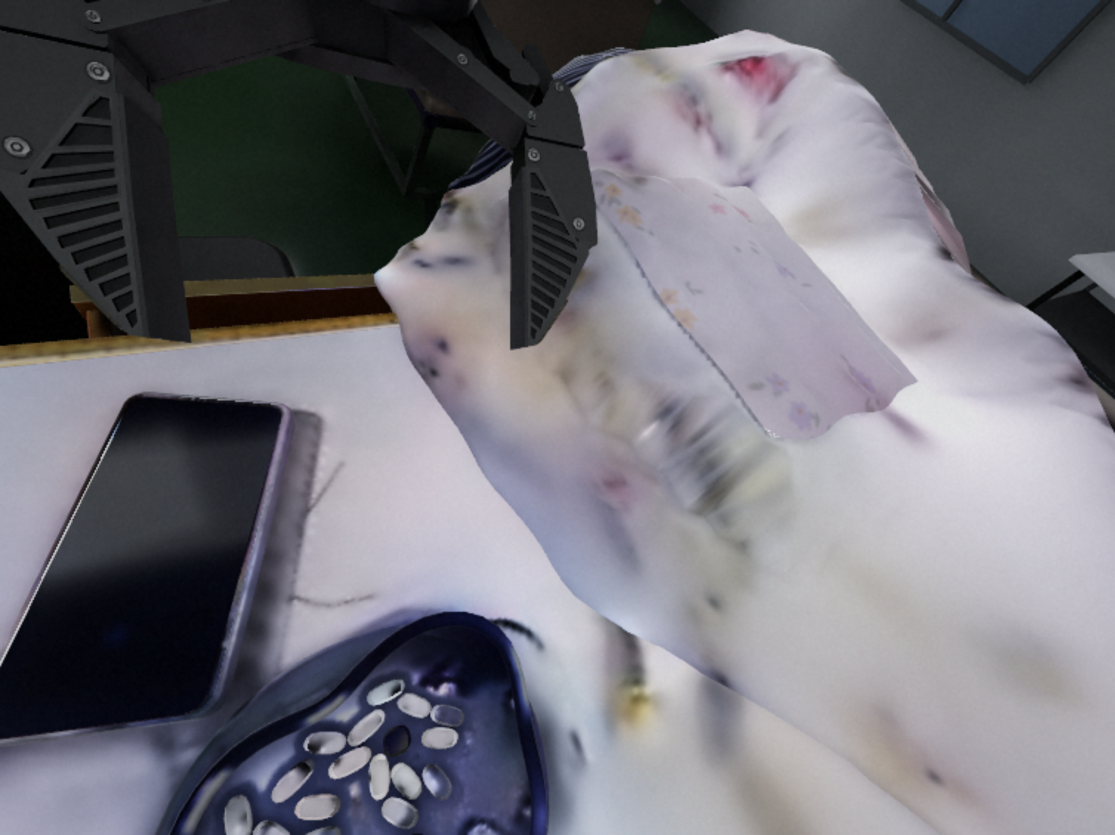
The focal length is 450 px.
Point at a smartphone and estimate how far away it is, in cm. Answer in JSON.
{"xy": [182, 466], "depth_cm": 23.1}
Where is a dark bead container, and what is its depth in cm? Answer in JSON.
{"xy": [507, 735], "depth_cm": 23.1}
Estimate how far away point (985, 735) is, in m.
0.288
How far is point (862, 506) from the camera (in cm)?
29.8
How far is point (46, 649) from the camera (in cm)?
17.9
